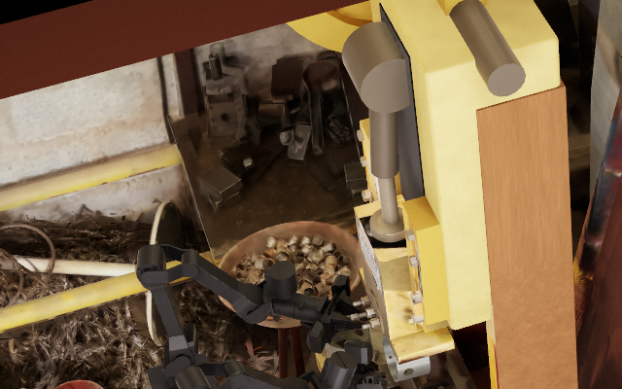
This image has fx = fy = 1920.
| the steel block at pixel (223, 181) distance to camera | 5.0m |
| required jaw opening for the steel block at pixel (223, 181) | 0.1m |
